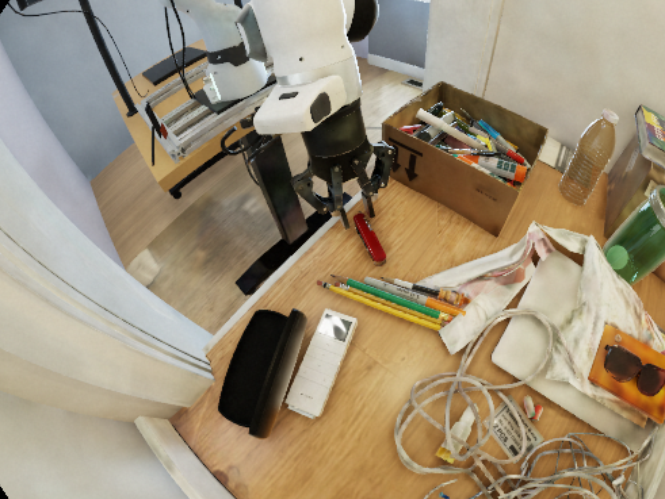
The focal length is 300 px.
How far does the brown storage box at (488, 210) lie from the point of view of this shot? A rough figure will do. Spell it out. thirty-nine centimetres
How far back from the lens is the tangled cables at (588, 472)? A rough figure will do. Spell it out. eighteen centimetres
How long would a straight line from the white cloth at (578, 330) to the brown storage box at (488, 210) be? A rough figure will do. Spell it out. twenty-two centimetres
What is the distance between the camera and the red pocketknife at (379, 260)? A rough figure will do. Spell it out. forty centimetres
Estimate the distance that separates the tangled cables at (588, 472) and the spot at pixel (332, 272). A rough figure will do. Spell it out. forty-three centimetres
